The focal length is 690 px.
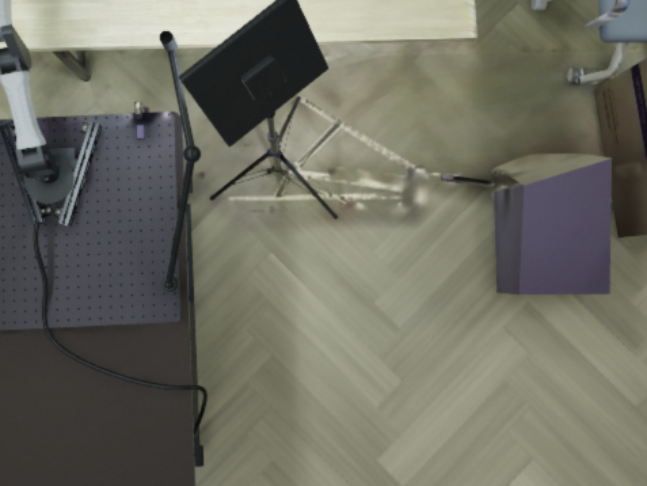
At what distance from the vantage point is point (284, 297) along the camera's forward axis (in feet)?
8.869

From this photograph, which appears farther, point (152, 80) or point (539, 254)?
point (152, 80)

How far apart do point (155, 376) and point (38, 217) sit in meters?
0.549

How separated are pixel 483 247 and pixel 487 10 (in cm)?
96.0

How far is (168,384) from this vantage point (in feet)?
6.287

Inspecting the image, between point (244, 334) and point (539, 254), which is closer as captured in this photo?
point (539, 254)

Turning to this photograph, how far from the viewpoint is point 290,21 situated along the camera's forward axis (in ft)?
5.152

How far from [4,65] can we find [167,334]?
0.829 metres

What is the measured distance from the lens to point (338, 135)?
2.742 meters

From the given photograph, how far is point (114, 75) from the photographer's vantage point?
8.897 ft

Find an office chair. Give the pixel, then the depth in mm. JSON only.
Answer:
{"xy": [638, 3], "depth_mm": 2374}

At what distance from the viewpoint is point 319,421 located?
2.688 m

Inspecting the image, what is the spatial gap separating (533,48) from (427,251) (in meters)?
0.928

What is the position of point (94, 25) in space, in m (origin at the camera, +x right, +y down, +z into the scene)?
(-0.689, -0.654, 2.023)

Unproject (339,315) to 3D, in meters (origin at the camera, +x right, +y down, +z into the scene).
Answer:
(0.063, 0.283, 2.710)

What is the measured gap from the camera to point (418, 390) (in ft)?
8.895

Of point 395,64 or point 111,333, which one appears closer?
point 111,333

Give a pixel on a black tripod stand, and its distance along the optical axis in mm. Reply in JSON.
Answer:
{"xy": [273, 152], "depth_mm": 2266}

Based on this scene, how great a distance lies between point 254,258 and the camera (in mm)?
2705
